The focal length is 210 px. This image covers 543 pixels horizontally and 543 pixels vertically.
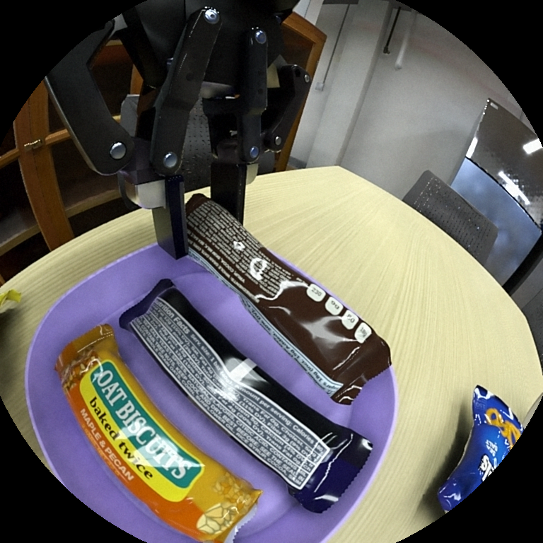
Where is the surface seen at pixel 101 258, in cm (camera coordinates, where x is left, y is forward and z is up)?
(14.9, 13.7, 1.1)

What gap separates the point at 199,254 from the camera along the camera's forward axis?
8.5 centimetres

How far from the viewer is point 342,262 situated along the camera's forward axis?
208mm

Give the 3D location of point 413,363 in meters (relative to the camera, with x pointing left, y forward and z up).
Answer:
(-0.121, 0.135, -0.078)

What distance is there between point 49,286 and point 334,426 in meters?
0.227

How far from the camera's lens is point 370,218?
32.1 cm

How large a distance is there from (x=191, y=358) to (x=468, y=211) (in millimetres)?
1002

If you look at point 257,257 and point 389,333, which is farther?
point 389,333

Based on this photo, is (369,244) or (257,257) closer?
(257,257)

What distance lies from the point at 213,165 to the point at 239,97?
0.039 meters

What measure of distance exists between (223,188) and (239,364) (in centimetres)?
8.7

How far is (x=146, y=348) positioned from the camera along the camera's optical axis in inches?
3.42

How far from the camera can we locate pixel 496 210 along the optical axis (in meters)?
0.737

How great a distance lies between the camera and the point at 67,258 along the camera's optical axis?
0.125m

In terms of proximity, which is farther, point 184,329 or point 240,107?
point 184,329

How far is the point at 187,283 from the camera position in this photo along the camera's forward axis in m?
0.140

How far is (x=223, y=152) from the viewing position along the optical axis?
0.294 feet
